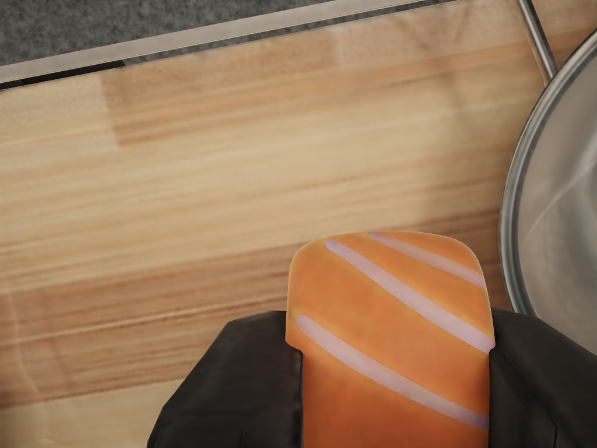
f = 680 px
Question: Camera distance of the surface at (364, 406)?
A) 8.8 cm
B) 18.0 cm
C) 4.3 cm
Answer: A

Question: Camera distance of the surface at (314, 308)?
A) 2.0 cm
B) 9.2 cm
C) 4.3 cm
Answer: B

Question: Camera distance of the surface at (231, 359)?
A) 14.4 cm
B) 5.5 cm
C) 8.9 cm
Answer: C

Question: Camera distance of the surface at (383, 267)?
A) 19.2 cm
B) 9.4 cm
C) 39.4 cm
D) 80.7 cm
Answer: B

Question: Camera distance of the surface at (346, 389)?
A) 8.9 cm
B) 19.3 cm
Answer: A

